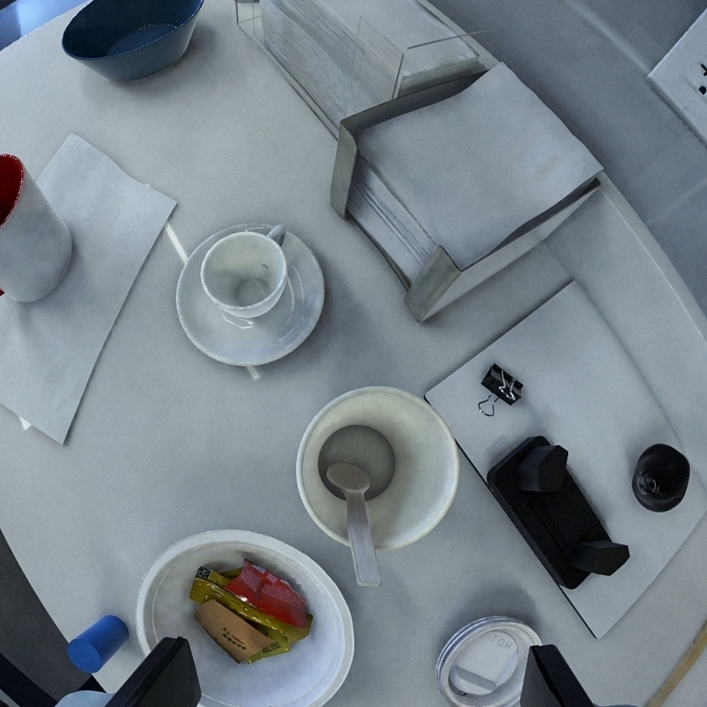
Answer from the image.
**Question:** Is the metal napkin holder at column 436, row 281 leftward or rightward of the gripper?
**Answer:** right

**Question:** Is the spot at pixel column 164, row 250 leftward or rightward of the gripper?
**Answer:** left

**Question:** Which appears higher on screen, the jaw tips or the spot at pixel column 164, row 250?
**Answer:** the spot at pixel column 164, row 250

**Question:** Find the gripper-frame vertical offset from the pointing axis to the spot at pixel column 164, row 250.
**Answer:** up by 18.3 cm

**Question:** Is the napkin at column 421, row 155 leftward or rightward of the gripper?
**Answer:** right

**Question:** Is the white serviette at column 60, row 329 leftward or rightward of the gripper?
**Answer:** left

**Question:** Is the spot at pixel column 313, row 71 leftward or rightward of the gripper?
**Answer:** left

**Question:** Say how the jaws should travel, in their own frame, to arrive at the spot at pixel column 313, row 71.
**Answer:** left by 6.2 cm, up by 36.6 cm, forward by 25.2 cm

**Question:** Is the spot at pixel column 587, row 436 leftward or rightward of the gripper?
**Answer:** right

